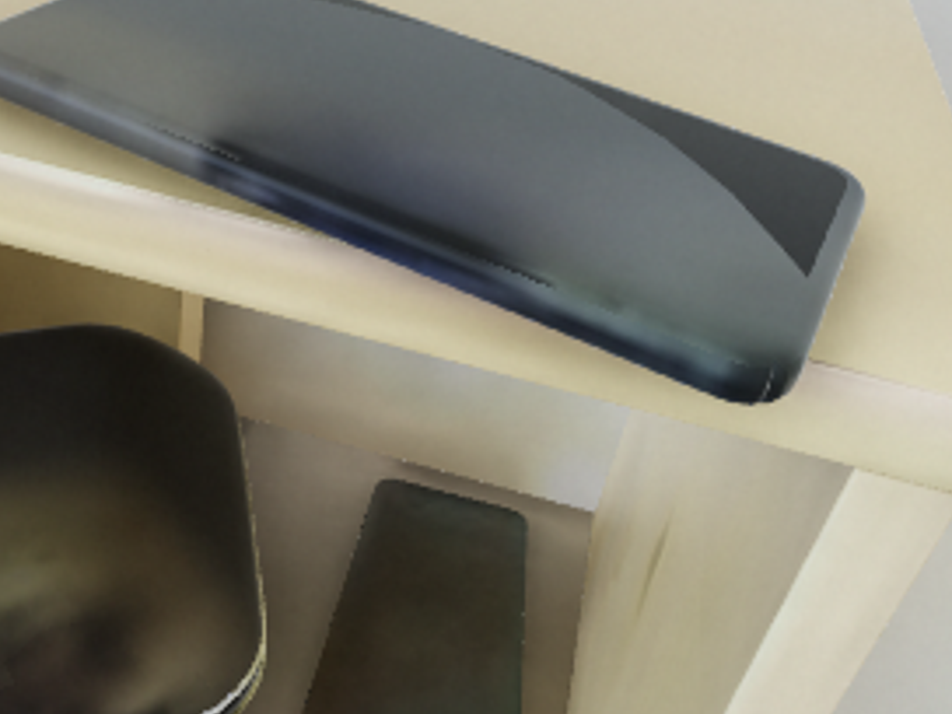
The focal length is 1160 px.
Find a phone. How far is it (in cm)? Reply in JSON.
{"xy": [526, 183], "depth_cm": 18.0}
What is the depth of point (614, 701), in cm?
34.1
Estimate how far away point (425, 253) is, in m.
0.165
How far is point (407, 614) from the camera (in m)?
0.465
